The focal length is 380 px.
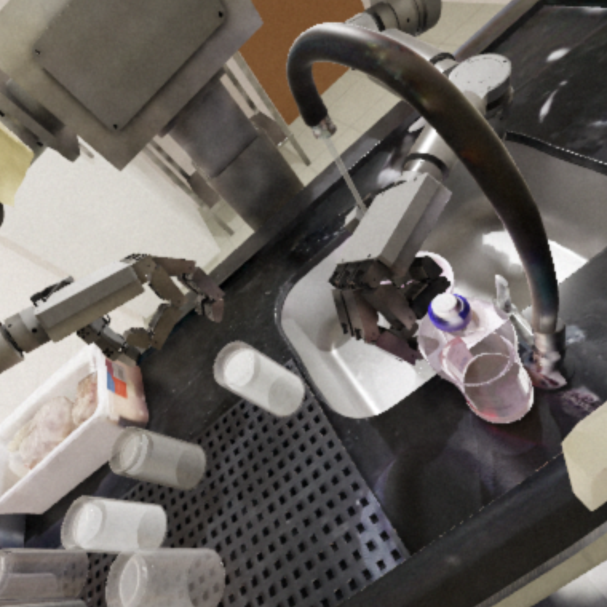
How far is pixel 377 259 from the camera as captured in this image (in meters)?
0.370

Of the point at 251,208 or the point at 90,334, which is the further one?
the point at 251,208

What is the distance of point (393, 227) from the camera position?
373 millimetres

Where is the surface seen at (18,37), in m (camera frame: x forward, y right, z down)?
(0.412, -0.352, -0.328)

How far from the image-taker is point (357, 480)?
0.447 metres

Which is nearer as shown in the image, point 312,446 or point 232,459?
point 312,446

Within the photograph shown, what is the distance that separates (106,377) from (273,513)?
1.130 ft

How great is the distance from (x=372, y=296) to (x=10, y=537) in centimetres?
78.3

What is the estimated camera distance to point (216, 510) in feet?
1.682

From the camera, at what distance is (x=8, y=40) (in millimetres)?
409

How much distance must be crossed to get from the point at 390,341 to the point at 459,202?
1.387 ft

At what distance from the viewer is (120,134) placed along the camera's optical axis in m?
0.531

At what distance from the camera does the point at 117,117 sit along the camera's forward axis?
0.513 meters

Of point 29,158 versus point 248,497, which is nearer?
point 29,158

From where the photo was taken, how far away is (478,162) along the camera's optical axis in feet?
0.705

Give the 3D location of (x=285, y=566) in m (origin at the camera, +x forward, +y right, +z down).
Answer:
(0.441, -0.025, 0.293)

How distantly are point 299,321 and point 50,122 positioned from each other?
512 millimetres
